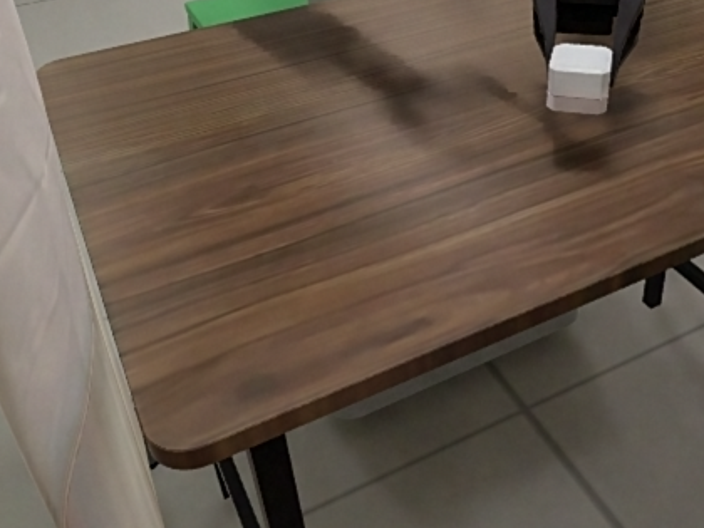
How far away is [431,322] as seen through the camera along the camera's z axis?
1.920ft

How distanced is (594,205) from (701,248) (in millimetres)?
91

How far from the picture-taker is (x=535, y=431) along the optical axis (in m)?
1.407

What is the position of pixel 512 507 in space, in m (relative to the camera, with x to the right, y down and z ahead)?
(0.250, 0.366, 1.307)

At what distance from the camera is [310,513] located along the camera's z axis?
1.347m

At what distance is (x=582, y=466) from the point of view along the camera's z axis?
1.344 meters

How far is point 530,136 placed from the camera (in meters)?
0.756

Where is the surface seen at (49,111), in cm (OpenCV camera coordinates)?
(-29.4, -15.5, 87.3)

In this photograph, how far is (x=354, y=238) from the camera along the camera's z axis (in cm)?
66.6

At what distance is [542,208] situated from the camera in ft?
2.201

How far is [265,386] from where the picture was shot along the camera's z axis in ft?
1.834

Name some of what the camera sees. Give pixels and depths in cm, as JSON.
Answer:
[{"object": "white ring box", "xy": [585, 79], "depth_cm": 64.9}]
